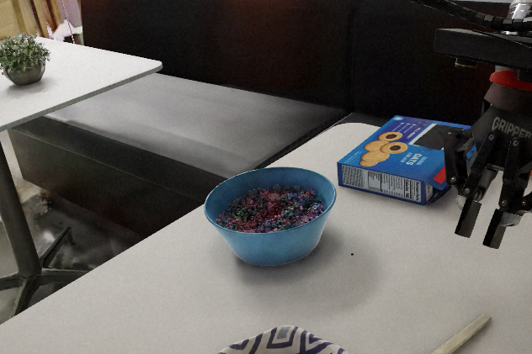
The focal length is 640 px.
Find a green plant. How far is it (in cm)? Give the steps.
Position in the image: (22, 64)
Edges: (8, 79), (32, 34)
Apparent span = √((32 - 8)² + (79 - 34)²) = 51 px
True span ≈ 13.5 cm
Distance = focal length · true span / apparent span = 640 · 13.5 / 51 = 169.4 cm
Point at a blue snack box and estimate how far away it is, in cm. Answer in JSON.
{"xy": [406, 146], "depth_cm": 98.3}
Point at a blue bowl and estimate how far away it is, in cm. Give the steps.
Position in the image: (279, 249)
Edges: (206, 216), (329, 216)
Apparent span = 329 - 206 = 123 px
True span ≈ 16.0 cm
Distance = focal length · true span / apparent span = 640 · 16.0 / 123 = 83.3 cm
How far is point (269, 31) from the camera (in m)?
2.02
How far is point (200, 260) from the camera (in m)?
0.84
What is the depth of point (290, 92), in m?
2.02
